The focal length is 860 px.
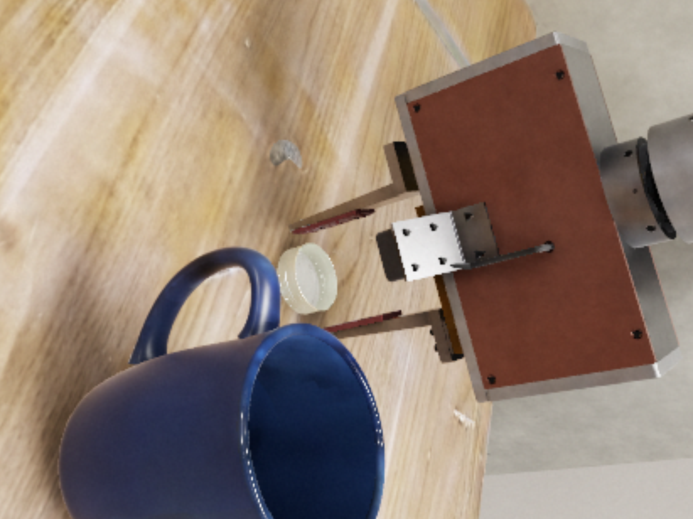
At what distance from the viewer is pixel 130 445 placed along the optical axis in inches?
11.67

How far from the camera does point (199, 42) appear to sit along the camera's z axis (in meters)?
0.47

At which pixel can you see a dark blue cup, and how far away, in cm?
(155, 469), 28.8 cm

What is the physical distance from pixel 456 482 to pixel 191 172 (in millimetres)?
284

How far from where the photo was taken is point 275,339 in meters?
0.29

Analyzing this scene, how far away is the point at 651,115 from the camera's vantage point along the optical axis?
3.439 ft

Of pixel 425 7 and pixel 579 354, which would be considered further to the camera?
pixel 425 7

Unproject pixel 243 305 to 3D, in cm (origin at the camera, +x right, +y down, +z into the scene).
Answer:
(-5.4, 2.4, 45.0)

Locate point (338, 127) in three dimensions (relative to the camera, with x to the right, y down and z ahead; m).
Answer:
(-0.006, -0.088, 0.572)

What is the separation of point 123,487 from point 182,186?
0.586 feet

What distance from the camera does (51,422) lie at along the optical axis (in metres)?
0.34

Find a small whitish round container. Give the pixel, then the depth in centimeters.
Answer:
(295, 277), 47.0 centimeters

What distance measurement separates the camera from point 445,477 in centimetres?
57.8

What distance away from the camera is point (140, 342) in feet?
1.12

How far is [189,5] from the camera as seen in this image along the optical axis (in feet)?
1.55

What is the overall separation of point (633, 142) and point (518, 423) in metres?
1.27

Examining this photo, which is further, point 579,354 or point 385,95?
point 385,95

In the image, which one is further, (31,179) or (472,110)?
(472,110)

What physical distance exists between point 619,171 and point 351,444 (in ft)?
0.52
